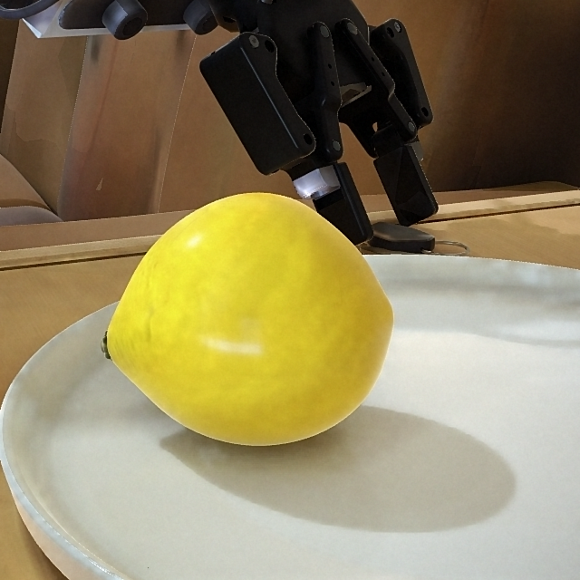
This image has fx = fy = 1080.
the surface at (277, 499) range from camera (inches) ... 11.3
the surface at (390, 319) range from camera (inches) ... 12.1
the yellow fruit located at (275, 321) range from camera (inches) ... 11.1
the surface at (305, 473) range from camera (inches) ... 11.8
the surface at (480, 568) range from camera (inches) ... 10.2
